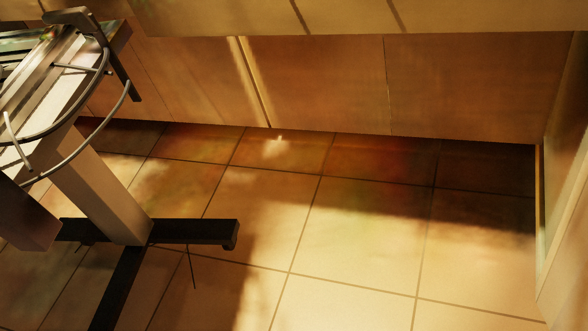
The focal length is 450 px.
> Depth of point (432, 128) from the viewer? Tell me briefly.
Seen from the camera, point (432, 128) lies at a depth of 1.33 m.
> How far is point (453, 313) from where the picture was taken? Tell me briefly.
In camera coordinates, point (453, 313) has a depth of 1.10 m.
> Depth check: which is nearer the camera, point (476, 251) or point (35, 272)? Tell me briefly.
Measured from the camera, the closer of point (476, 251) and point (35, 272) is point (476, 251).
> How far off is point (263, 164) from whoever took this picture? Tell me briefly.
Measured from the camera, point (263, 164) is 1.57 m away.
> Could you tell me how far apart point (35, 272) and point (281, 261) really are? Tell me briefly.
The Euclidean distance from point (35, 272) to point (281, 261) measures 0.85 m.
